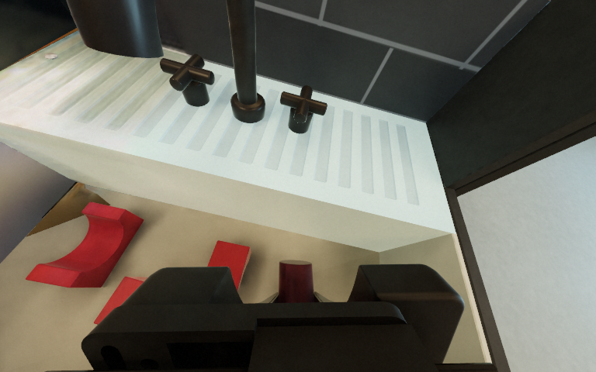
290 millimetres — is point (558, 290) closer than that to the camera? Nope
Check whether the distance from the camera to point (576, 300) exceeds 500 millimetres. Yep
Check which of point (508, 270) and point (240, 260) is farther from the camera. Point (508, 270)
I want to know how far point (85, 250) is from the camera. About 149 millimetres
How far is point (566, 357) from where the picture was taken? About 610 millimetres
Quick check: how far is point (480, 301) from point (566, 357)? About 1089 millimetres
